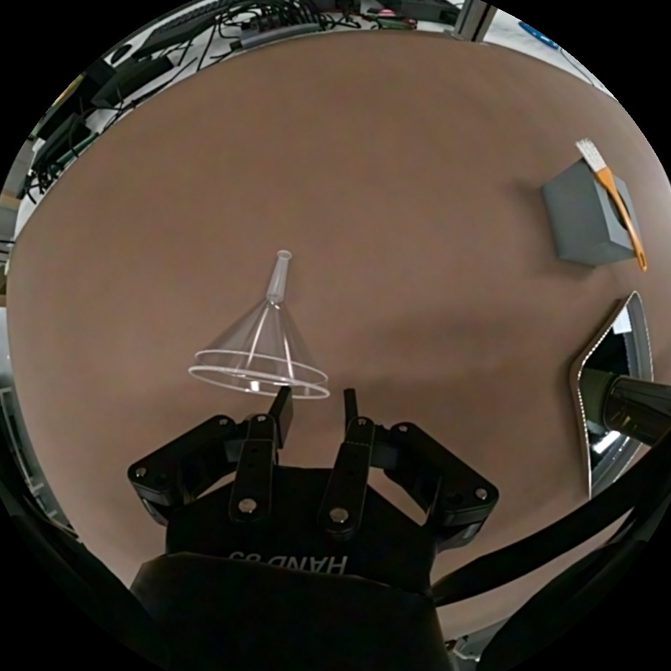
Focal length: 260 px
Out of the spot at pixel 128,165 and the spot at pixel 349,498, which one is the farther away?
The spot at pixel 128,165, I'd say.

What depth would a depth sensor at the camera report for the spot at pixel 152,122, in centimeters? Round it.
21 cm or so.

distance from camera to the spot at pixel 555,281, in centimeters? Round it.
About 20 cm.

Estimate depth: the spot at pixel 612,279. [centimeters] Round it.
The spot at pixel 612,279 sits about 19 cm away.

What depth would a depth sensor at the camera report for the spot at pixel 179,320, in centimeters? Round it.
Approximately 22 cm.

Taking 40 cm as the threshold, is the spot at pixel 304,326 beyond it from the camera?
No.

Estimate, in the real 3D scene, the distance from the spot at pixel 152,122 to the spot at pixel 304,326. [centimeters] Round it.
They're about 40 cm apart.

